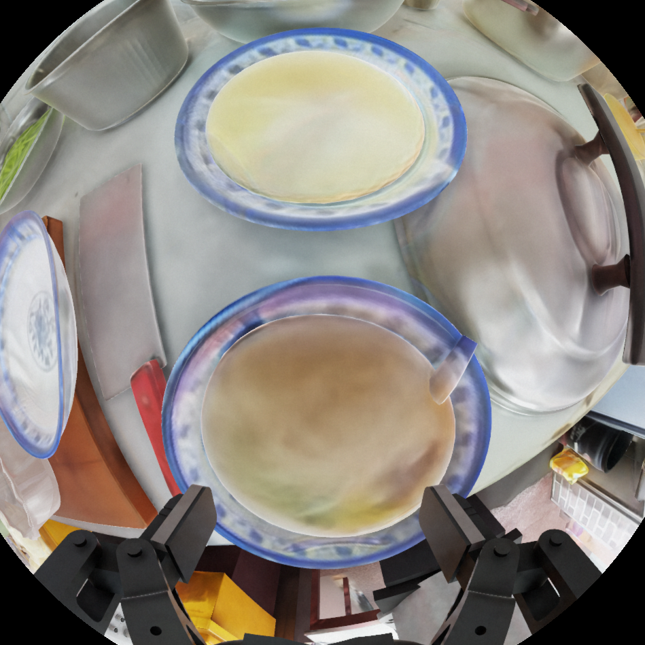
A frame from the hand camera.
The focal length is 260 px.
**Estimate the camera's range to the steel pot located at (135, 89). (in m) Use a full sentence.**
The distance from the camera to the steel pot located at (135, 89) is 0.122 m.

**Depth of the cleaver located at (107, 294) from the viewer? (in m) Use a full sentence.**
In this image, the depth of the cleaver located at (107, 294) is roughly 0.154 m.

**From the camera's viewpoint, is the spot at pixel (398, 175) closer in than the spot at pixel (236, 565)?**
Yes.

**For this image, determine the depth of the spot at pixel (427, 219). (in m) Use a full sentence.**
From the viewpoint of this photo, the spot at pixel (427, 219) is 0.142 m away.

**At what distance from the camera does the spot at pixel (612, 296) appear? (in m) Use a full sentence.**
From where the picture was taken, the spot at pixel (612, 296) is about 0.120 m away.

**Compute the depth of the spot at pixel (523, 228) in camera coordinates. (in m) Use a full sentence.**
Judging by eye, the spot at pixel (523, 228) is 0.122 m from the camera.

**the spot at pixel (185, 162) further than 0.2 m from cam**
No.

**Say how far the cleaver located at (107, 294) is from the steel pot located at (135, 89). (in m) Use a full sentence.**
In the real scene, the cleaver located at (107, 294) and the steel pot located at (135, 89) are separated by 0.185 m, point to point.

